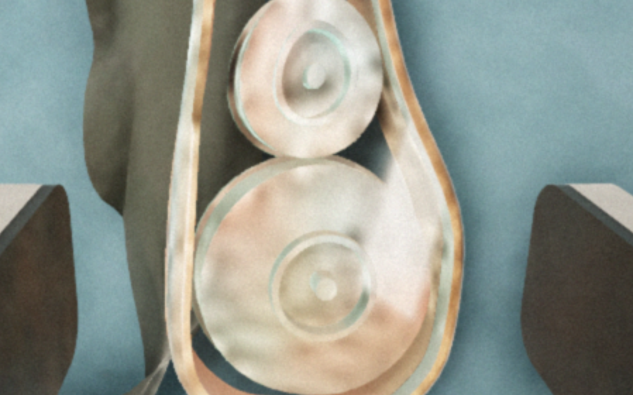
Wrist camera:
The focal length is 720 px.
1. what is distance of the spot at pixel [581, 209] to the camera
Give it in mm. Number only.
75
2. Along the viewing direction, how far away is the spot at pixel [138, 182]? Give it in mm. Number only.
109
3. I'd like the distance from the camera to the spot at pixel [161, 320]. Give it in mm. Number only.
116
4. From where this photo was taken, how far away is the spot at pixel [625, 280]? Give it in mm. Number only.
67
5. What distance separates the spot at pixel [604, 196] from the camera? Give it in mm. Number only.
78
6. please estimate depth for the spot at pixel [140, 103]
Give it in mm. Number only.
107
